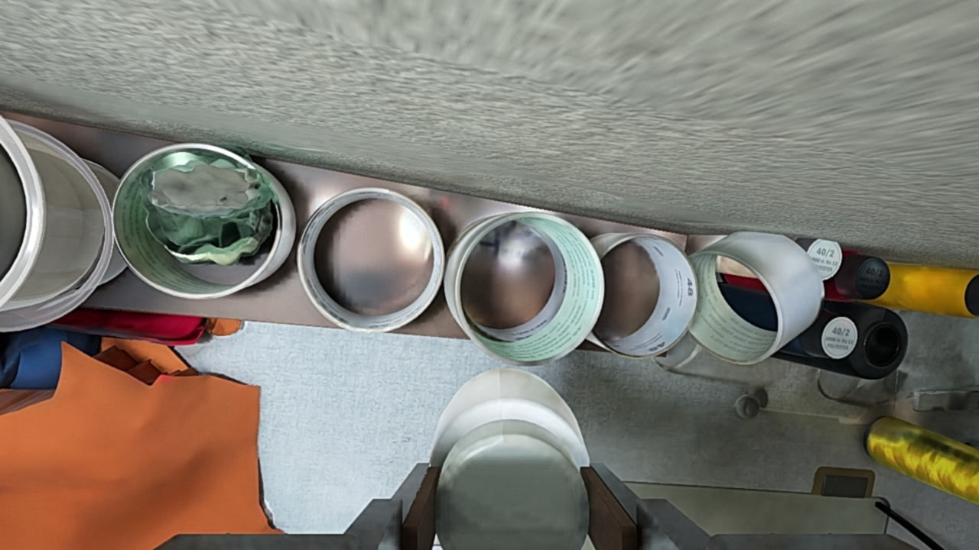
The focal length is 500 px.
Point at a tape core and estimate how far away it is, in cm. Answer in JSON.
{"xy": [538, 348], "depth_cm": 28.4}
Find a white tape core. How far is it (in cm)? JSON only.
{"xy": [681, 299], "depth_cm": 34.8}
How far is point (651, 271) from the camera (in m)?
0.373
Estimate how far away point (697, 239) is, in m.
0.432
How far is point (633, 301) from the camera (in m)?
0.372
